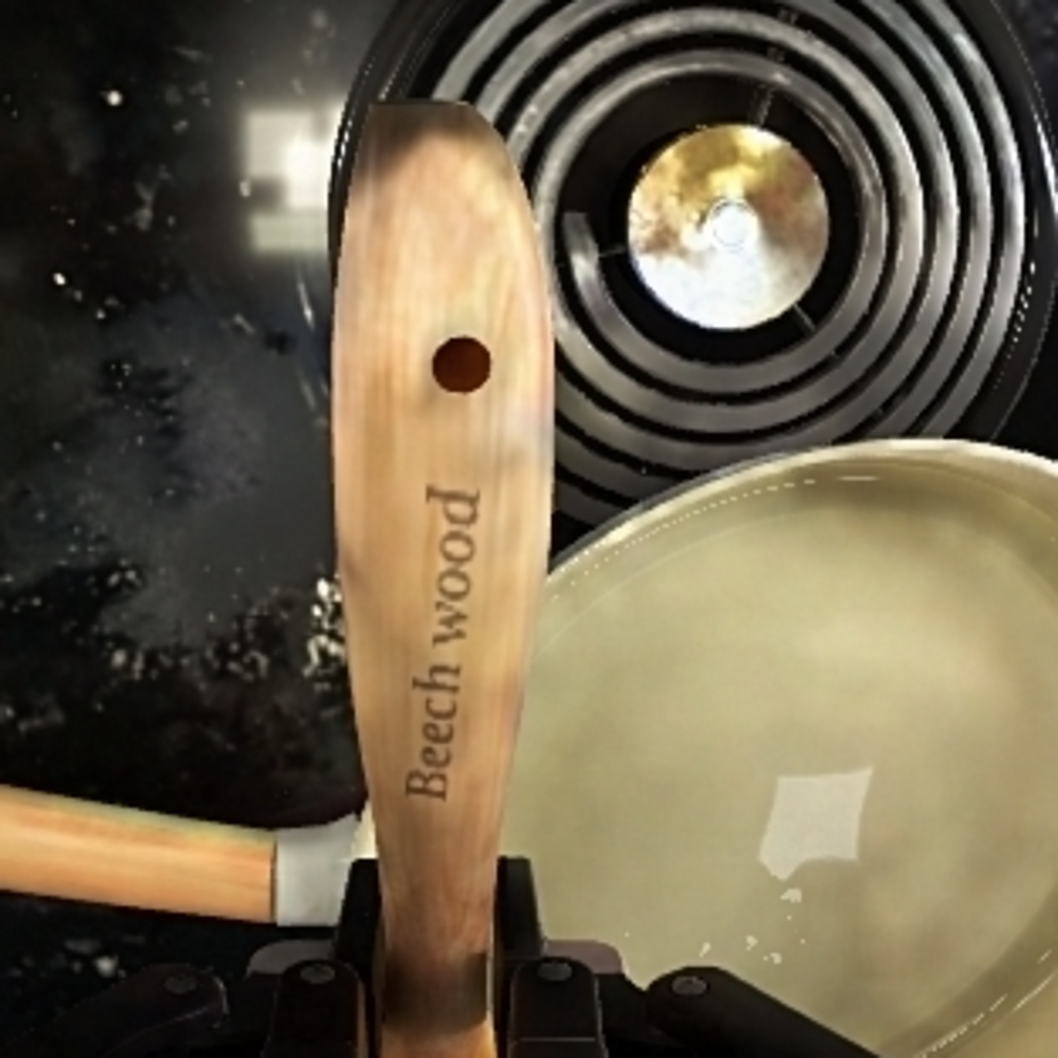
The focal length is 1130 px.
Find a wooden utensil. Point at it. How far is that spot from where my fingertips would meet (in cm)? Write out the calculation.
Where the fingertips would meet: pixel (440, 910), depth ≈ 18.9 cm
Wooden utensil: pixel (430, 613), depth ≈ 11.5 cm
Forward = object depth - fingertip depth = 11.5 - 18.9 = -7.4 cm
Right of the fingertips ≈ 0.0 cm
Down from the fingertips ≈ -6.7 cm
Total distance = √(forward² + right² + down²) = √((-7.4)² + 0.0² + (-6.7)²) = 10.0 cm
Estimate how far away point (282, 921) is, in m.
0.300
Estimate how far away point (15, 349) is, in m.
0.313
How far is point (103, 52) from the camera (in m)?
0.295
